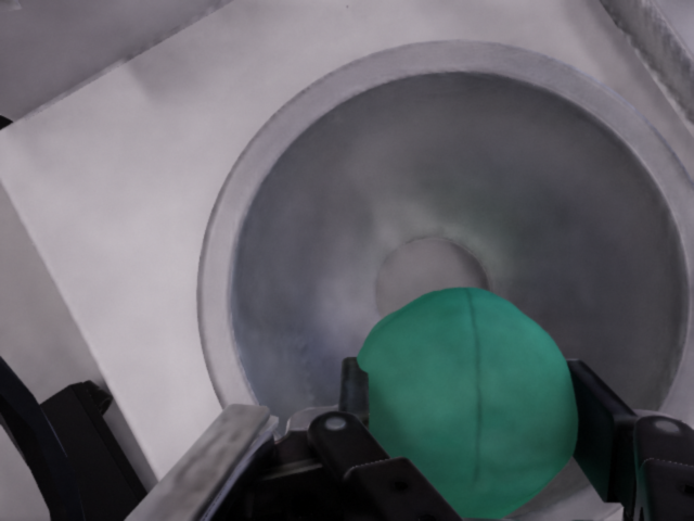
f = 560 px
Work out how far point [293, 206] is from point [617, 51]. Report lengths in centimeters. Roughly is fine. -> 12 cm
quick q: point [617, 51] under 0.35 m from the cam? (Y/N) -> Y
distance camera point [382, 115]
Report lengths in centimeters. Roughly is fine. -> 20 cm
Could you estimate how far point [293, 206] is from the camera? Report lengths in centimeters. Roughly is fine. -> 21 cm
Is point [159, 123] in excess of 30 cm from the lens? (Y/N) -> N
